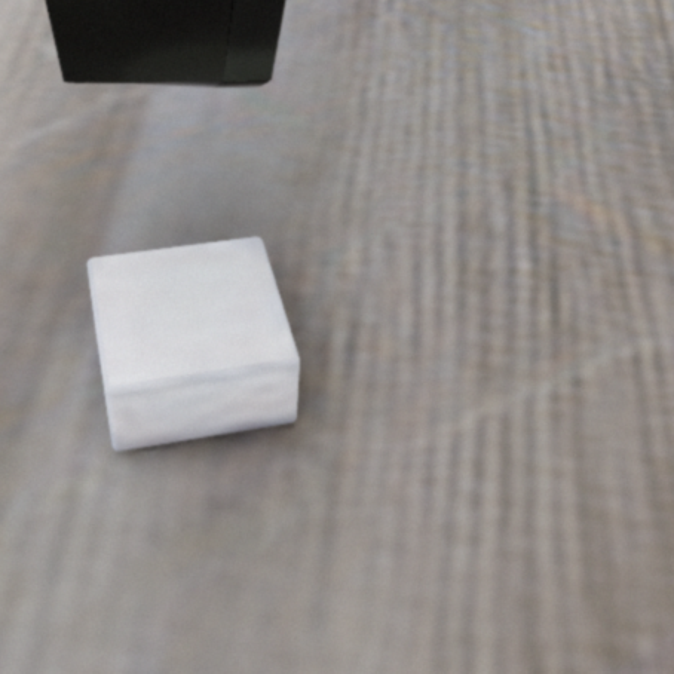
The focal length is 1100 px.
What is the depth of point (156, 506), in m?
0.166
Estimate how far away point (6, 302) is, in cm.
19.5
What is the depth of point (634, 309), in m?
0.201
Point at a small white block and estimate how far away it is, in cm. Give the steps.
Pixel: (232, 362)
Edge pixels: (99, 355), (290, 328)
Size in the image = √((290 − 99)² + (355 − 328)²) = 193 px
Physical size ≈ 2.9 cm
Depth = focal length × physical size ÷ size in the image = 1100 × 2.9 ÷ 193 = 16.5 cm
